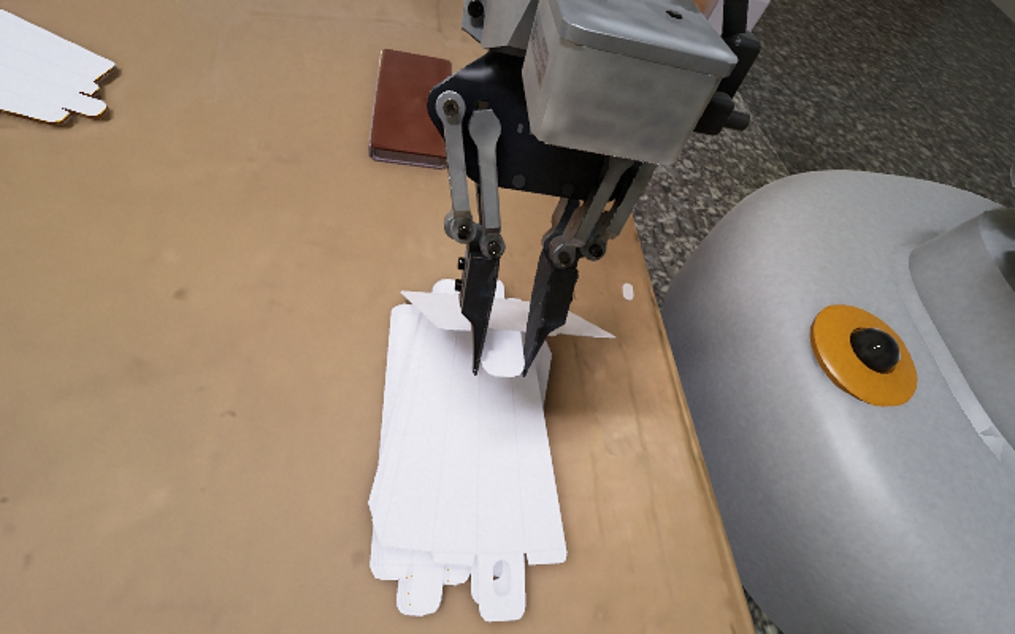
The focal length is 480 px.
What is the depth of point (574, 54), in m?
0.103
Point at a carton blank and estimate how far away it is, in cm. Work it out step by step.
Pixel: (452, 458)
Edges: (388, 451), (556, 492)
Size in the image = sqrt((556 - 388)^2 + (492 - 451)^2) = 173 px
Physical size ≈ 13.0 cm
Distance from the camera = focal length * physical size / size in the image = 480 * 13.0 / 173 = 36.1 cm
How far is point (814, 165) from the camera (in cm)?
100.7
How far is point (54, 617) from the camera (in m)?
0.278
